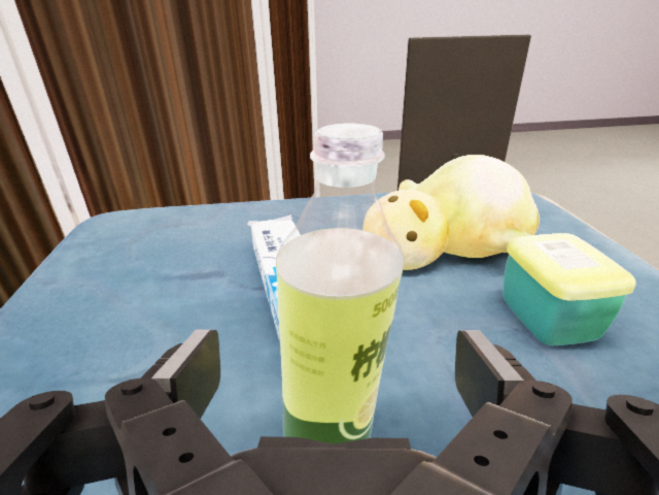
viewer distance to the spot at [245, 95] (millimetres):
1066
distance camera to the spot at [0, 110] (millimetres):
700
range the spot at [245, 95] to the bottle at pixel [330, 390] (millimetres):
1010
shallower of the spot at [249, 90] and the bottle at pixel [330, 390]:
bottle at pixel [330, 390]
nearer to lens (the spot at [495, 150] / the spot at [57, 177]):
spot at [57, 177]
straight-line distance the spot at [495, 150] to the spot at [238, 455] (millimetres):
1366
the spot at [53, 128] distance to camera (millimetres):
761
